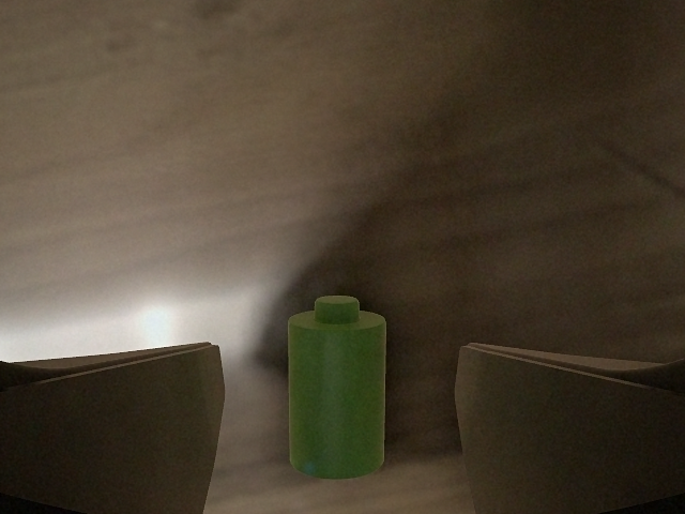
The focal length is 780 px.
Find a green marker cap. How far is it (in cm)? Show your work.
Location: (326, 367)
Endpoints: (337, 295), (337, 479)
Apparent size = 479 − 295 = 184 px
Physical size ≈ 3.0 cm
Depth = focal length × physical size / apparent size = 780 × 3.0 / 184 = 12.7 cm
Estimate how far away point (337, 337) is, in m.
0.122
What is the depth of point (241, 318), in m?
0.138
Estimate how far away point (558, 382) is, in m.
0.073
